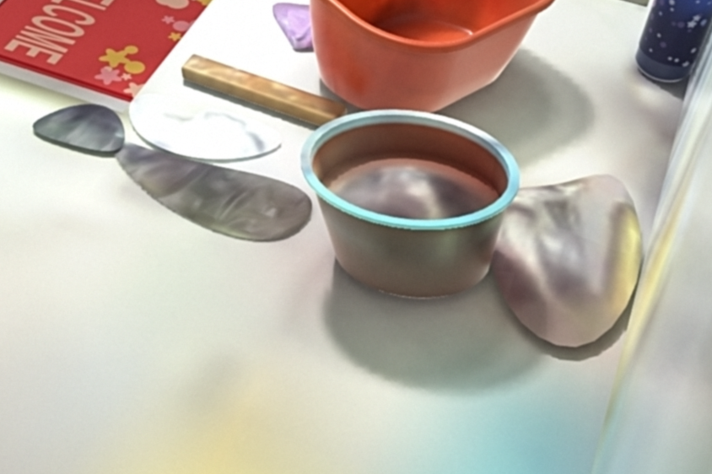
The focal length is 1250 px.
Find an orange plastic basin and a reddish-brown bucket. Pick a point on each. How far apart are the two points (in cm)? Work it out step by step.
Orange plastic basin: at (440, 13), depth ≈ 144.3 cm
Reddish-brown bucket: at (374, 175), depth ≈ 111.8 cm
Offset across the image ≈ 22.3 cm
Depth offset = 144.3 - 111.8 = 32.5 cm
Total distance = sqrt(offset across the image^2 + depth offset^2) = sqrt(22.3^2 + 32.5^2) = 39.4 cm
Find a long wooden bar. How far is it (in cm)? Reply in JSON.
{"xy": [302, 110], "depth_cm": 128.6}
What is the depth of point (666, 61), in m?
1.368
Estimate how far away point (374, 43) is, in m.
1.235
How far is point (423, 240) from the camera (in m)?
1.055
